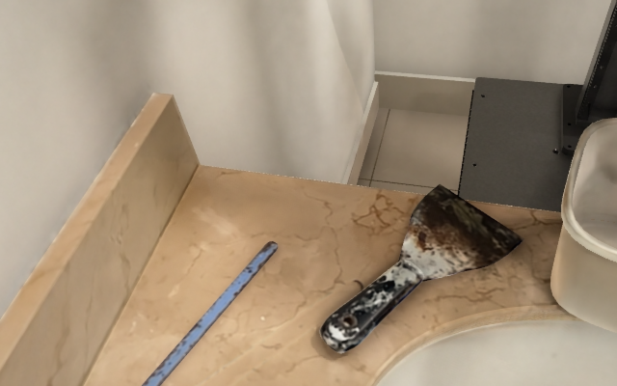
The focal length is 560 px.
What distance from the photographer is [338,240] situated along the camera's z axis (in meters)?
0.528

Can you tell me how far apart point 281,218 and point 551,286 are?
9.93 inches

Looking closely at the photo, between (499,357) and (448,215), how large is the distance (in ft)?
0.448

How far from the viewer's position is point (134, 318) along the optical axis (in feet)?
1.638

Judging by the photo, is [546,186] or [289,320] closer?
[289,320]

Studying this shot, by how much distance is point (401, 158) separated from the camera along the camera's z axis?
1.640m

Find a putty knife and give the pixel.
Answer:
(462, 243)

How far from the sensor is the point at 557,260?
1.412 ft

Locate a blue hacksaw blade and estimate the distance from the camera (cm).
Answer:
(199, 333), 48.0 cm

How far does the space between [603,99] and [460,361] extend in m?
0.718

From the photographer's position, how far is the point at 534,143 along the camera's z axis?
41.76 inches

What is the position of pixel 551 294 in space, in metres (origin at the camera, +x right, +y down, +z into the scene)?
(0.205, 0.086, 0.468)

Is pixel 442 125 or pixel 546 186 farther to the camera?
pixel 442 125

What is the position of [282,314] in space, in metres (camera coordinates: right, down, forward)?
(-0.022, 0.106, 0.485)

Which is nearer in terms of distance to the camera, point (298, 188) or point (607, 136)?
point (607, 136)

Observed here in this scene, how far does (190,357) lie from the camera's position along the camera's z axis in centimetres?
46.9

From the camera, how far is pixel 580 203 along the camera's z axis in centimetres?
49.1

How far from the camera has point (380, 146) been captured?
1.683 m

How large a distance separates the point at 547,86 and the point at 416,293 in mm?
844
